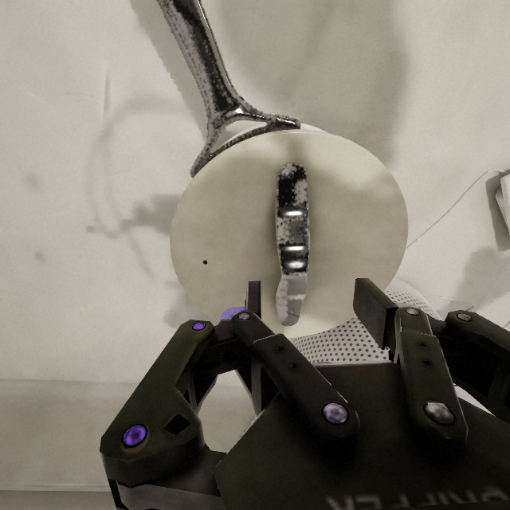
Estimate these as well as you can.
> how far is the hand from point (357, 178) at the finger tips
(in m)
0.098 metres
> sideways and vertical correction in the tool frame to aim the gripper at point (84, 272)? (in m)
left: 0.262 metres, down: 0.075 metres
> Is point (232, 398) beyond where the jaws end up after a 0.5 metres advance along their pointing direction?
no
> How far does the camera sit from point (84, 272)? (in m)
0.385 metres
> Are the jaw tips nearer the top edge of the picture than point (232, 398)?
yes
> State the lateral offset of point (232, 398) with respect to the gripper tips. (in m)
left: 0.068 metres
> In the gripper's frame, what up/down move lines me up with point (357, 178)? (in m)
up: 0.060 metres
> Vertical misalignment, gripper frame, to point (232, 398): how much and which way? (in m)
down: 0.335 metres
